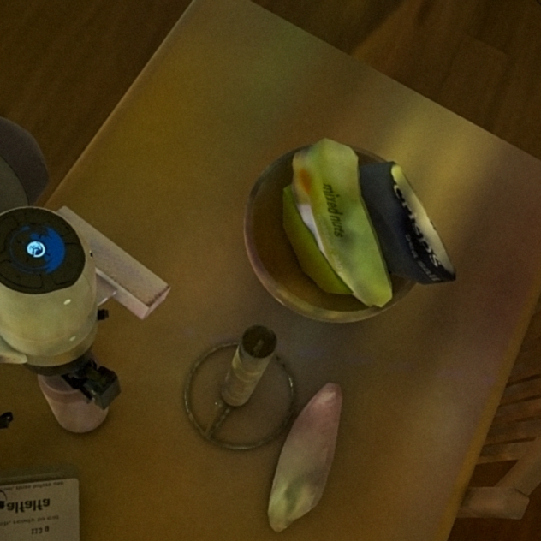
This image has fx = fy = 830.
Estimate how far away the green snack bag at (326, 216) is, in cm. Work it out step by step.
Physical size ≈ 22.1 cm
Edge pixels: (308, 147), (347, 294)
Size in the image = sqrt((347 - 308)^2 + (294 - 147)^2) = 152 px
Depth = focal length * physical size / size in the image = 830 * 22.1 / 152 = 120.7 cm
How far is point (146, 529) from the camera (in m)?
1.125
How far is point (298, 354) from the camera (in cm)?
126.5
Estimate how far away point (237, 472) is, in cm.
118.2
